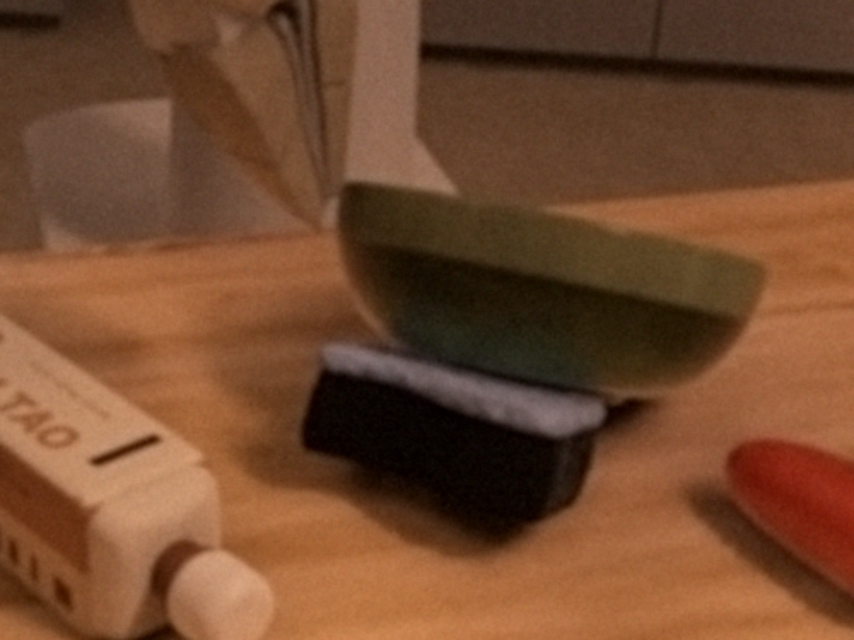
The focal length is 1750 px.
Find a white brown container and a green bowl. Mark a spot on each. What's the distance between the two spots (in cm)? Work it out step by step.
White brown container: pixel (77, 543), depth: about 61.5 cm
Green bowl: pixel (579, 320), depth: about 68.1 cm
Difference in the image plane: about 20.3 cm
Depth difference = 68.1 - 61.5 = 6.6 cm
Distance = sqrt(difference in the image plane^2 + depth difference^2) = sqrt(20.3^2 + 6.6^2) = 21.3 cm
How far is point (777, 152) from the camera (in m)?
2.289
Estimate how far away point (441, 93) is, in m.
2.451
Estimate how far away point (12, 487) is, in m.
0.641
